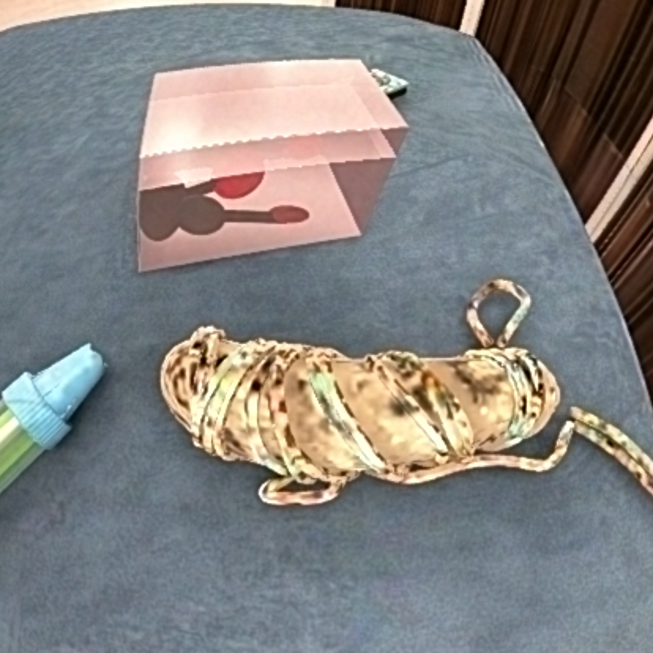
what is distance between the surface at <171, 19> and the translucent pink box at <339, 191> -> roughly 42.2 centimeters
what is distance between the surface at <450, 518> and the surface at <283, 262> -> roughly 15.1 centimeters
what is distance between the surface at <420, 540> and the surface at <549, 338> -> roughly 12.8 centimeters
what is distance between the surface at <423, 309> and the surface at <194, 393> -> roughly 12.6 centimeters
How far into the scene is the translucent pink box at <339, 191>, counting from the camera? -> roughly 21.5 centimeters
